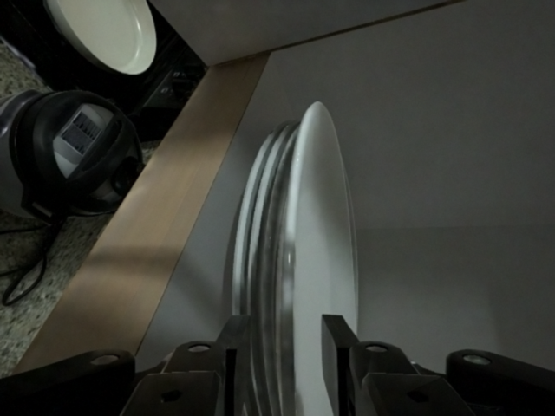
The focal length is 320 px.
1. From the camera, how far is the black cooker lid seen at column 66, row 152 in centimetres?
Approximately 52.9 centimetres
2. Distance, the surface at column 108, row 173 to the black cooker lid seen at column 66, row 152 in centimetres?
Approximately 7.2 centimetres
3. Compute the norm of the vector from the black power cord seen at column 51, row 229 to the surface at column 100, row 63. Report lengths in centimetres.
Approximately 39.4 centimetres
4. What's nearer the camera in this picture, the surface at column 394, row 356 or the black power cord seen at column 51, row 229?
The surface at column 394, row 356
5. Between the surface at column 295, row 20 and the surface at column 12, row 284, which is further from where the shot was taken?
The surface at column 12, row 284
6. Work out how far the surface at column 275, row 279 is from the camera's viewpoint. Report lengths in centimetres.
Approximately 16.0 centimetres
